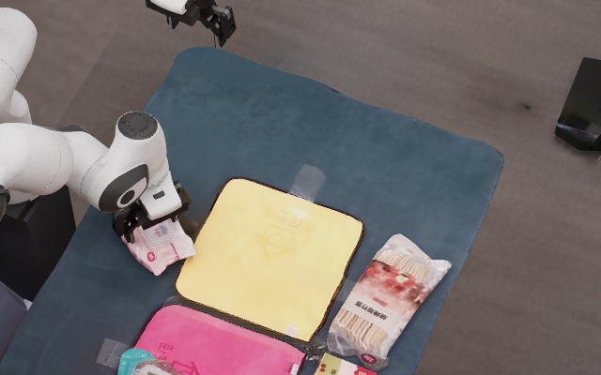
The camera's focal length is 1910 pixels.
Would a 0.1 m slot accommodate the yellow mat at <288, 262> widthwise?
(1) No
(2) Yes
(1)

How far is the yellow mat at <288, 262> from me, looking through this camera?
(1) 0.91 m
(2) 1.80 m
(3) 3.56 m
(3)

